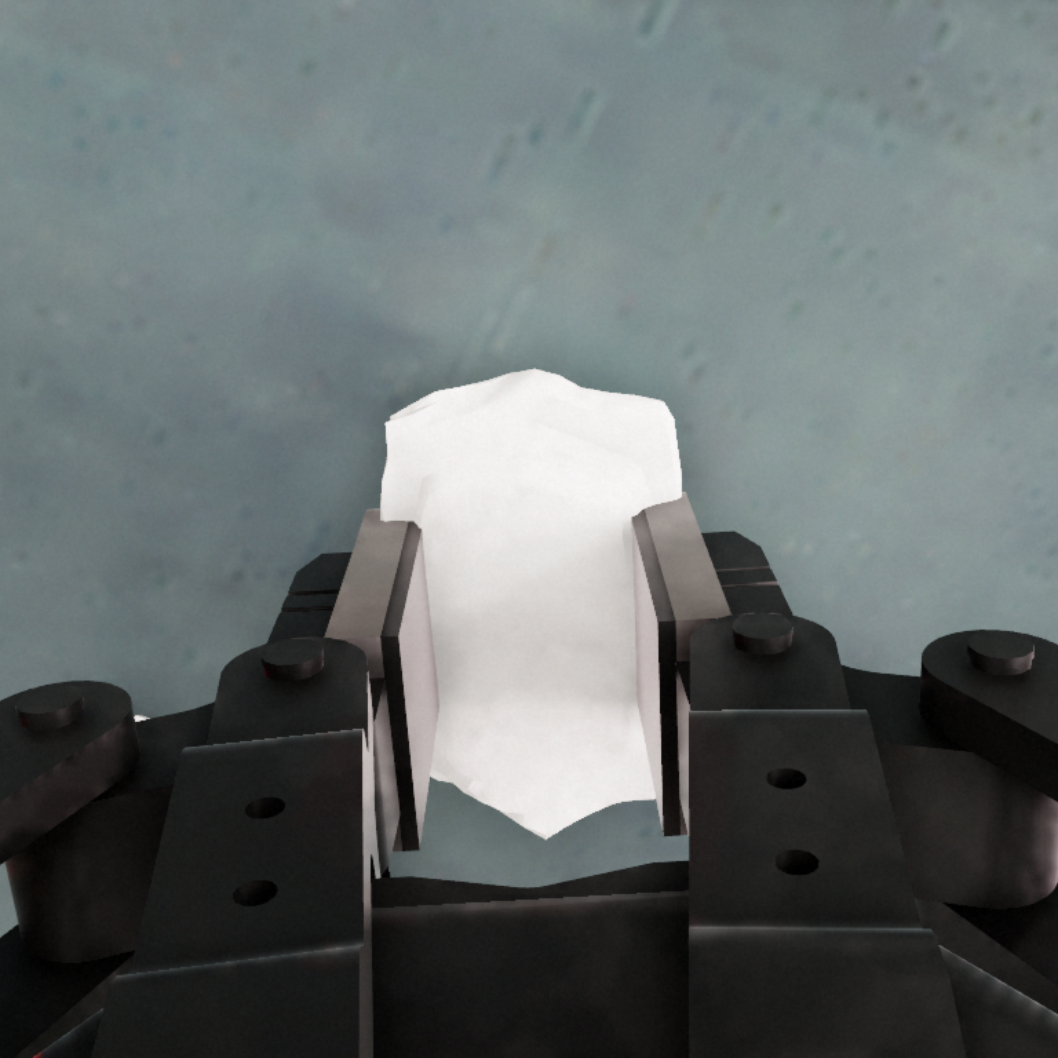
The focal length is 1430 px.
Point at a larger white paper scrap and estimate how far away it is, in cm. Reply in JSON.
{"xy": [565, 456], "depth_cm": 15.0}
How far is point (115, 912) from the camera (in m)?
0.112
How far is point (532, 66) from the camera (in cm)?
17.4
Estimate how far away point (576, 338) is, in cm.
18.6
